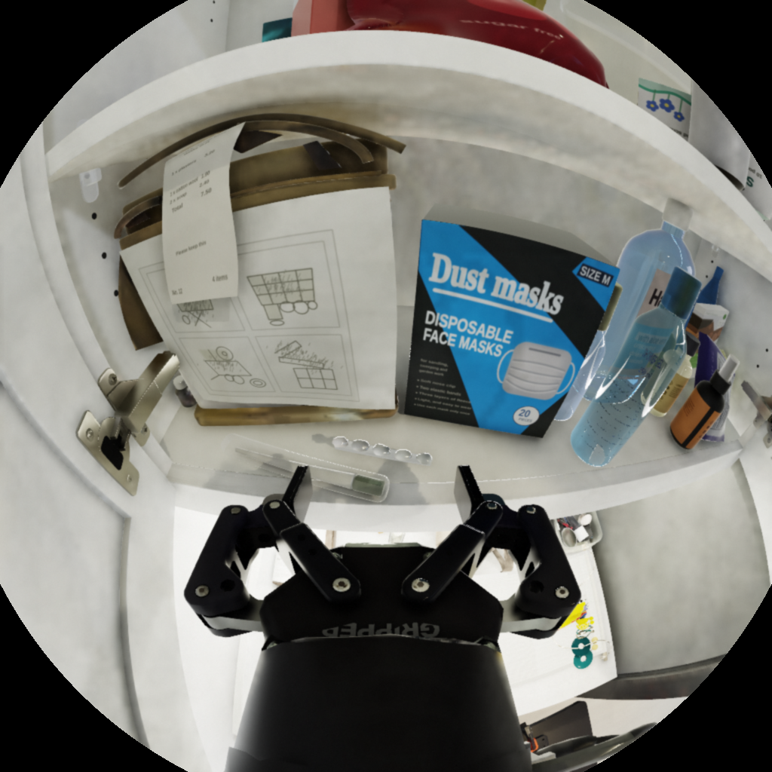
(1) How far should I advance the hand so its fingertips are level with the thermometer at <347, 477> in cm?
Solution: 1.2 cm ahead.
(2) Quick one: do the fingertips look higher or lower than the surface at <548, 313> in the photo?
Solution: The fingertips are lower in the photo.
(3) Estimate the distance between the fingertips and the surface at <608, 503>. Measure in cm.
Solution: The gap is 24.7 cm.
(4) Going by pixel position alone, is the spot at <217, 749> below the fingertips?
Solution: Yes.
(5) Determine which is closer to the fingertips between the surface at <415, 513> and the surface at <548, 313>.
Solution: The surface at <415, 513> is nearest.
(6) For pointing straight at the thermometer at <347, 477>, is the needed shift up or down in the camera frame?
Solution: Nudge it down.
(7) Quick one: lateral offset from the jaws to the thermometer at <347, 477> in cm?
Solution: From here, 2.6 cm to the left.
